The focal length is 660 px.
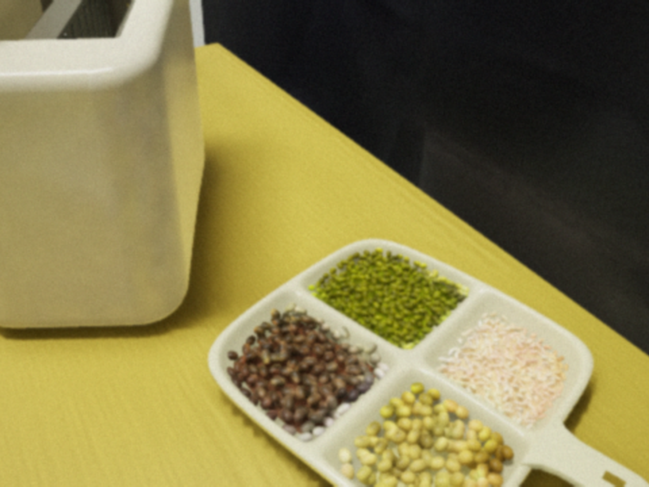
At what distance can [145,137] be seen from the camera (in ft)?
1.026

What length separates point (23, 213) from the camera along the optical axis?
324 mm

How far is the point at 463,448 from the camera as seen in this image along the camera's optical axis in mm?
307

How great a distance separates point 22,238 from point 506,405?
0.858 ft

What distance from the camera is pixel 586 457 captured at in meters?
0.301

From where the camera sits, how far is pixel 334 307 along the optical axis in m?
0.388

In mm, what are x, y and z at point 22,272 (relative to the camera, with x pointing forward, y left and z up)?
(346, 163, -16)

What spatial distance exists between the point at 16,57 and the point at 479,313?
27.9 centimetres

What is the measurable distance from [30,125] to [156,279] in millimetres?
107

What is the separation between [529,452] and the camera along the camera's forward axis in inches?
11.89

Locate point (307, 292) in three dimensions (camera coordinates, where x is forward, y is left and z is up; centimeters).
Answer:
(38.9, 1.0, -2.9)

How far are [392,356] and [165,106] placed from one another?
175 millimetres

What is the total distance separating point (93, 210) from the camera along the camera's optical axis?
12.83 inches

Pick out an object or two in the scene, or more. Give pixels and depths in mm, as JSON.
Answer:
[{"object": "white divided dish", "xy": [410, 387], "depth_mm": 340}, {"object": "cream toaster", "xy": [29, 199], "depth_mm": 319}]

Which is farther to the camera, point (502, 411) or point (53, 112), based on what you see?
point (502, 411)

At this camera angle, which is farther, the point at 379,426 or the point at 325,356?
the point at 325,356

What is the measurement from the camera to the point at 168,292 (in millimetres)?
372

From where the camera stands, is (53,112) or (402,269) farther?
(402,269)
